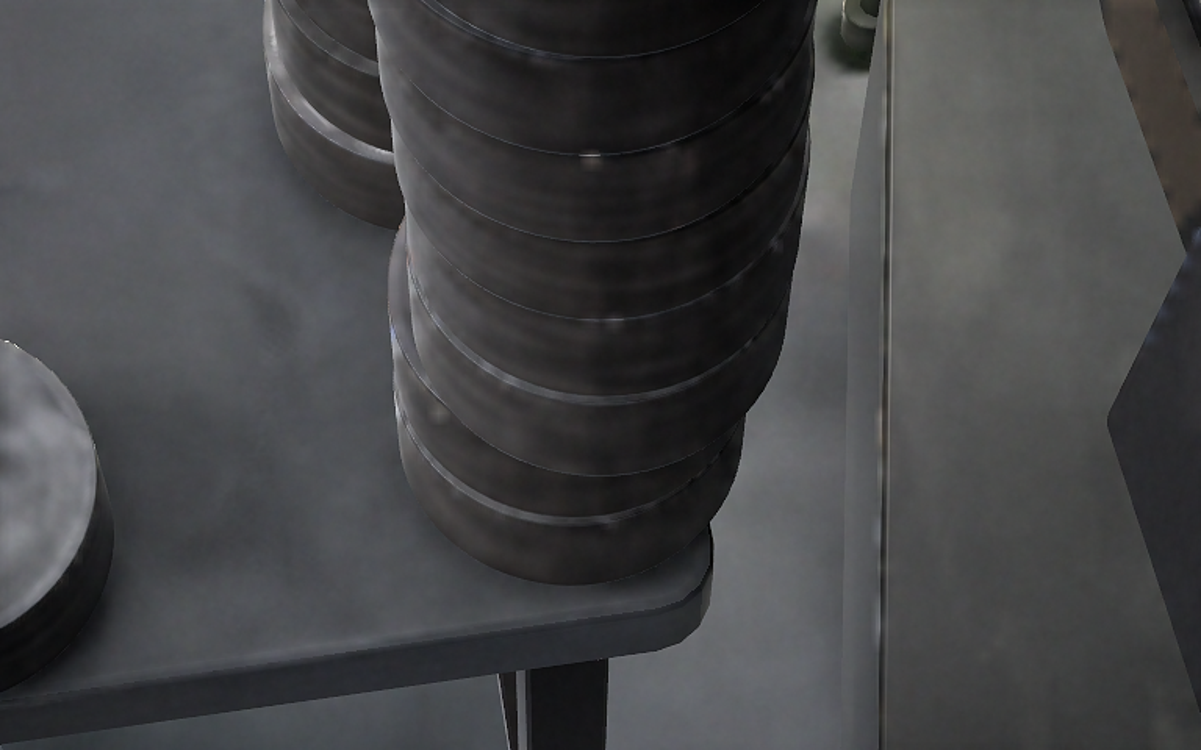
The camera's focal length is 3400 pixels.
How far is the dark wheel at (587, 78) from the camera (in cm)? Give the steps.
True span: about 7.5 cm
Edges: (409, 78), (768, 78)
Span in pixels = 768 - 409 = 359 px
Depth = focal length * true span / span in pixels = 3400 * 7.5 / 359 = 71.0 cm
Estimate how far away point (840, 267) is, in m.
1.619
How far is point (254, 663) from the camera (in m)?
0.931
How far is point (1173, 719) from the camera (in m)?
1.248
